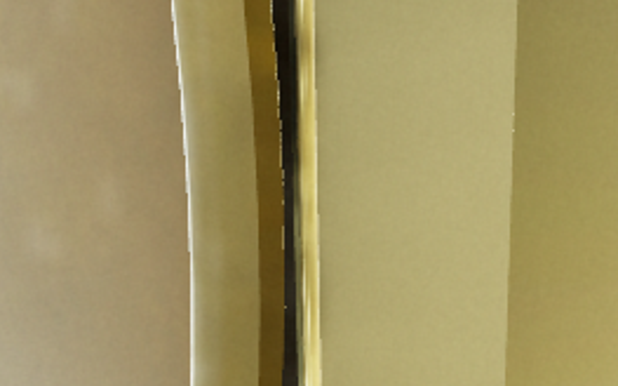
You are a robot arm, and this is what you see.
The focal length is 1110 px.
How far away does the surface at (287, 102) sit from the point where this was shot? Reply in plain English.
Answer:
119 mm or so.
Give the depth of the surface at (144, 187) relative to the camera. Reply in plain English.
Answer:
The camera is 133 mm from the surface at (144, 187).
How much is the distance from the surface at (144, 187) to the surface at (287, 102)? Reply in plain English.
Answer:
Straight line: 24 mm.
